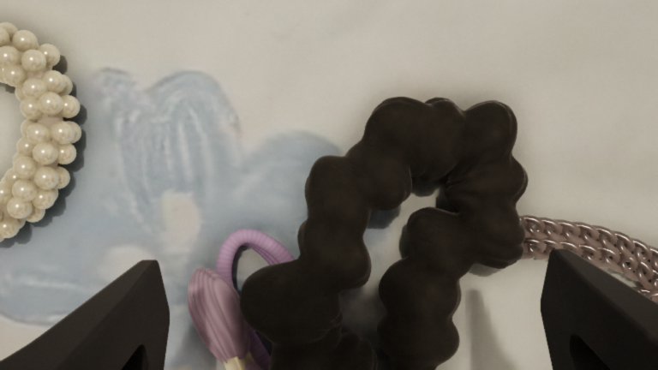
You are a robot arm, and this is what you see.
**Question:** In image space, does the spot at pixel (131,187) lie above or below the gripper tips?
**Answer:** Above

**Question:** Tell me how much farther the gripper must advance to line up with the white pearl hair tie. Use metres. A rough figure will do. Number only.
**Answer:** 0.06

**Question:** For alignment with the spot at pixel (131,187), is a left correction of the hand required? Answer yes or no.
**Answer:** Yes

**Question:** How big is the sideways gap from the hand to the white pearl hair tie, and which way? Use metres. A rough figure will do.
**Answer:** 0.07 left

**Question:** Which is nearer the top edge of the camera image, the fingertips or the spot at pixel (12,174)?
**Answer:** The spot at pixel (12,174)

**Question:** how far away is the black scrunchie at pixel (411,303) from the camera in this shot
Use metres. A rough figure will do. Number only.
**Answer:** 0.16

